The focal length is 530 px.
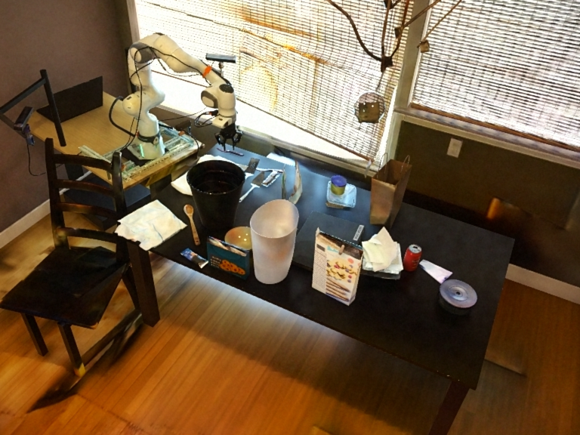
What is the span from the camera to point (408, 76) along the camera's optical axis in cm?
299.3

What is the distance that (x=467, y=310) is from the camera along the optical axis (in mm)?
2248

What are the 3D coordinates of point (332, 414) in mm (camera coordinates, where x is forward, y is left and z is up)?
(2688, -218, -1006)

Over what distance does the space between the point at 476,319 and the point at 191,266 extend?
126.8 centimetres

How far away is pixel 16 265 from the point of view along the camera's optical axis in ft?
11.021

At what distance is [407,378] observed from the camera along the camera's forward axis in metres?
2.869

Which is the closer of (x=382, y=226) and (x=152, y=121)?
(x=382, y=226)

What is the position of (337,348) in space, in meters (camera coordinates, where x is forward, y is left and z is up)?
(2.997, -0.273, -0.747)

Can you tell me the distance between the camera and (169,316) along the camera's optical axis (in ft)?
10.199

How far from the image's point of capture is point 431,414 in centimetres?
271.5

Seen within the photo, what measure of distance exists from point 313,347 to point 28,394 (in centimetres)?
151.4

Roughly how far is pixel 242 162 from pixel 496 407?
1.913 meters

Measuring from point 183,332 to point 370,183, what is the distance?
156.0 cm

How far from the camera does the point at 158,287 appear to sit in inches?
129.07

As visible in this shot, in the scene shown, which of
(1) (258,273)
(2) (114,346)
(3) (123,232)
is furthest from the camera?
(2) (114,346)

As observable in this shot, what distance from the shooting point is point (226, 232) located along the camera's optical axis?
2.574 metres

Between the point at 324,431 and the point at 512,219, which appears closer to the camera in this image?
the point at 324,431
